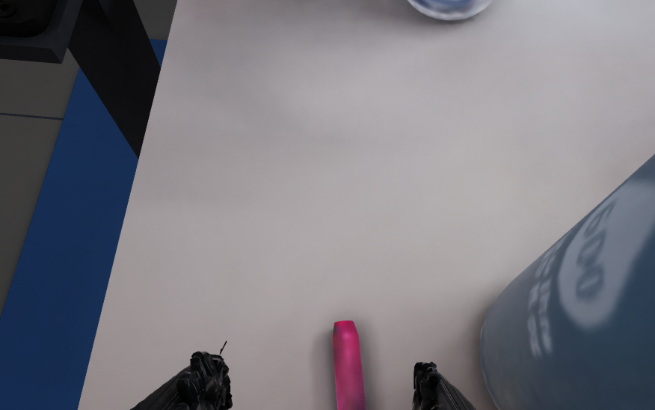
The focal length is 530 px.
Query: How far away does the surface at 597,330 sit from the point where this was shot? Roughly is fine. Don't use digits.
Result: twelve centimetres
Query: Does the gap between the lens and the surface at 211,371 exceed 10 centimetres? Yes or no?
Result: no
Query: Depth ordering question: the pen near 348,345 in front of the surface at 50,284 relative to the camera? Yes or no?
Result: yes
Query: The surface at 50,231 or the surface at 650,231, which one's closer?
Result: the surface at 650,231
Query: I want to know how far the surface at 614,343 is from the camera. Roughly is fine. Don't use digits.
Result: twelve centimetres
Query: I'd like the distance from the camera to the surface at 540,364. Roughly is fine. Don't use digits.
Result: sixteen centimetres
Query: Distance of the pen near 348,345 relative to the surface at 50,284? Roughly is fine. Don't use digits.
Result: eighty-nine centimetres
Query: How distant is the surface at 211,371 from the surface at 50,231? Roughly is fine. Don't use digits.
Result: one hundred three centimetres
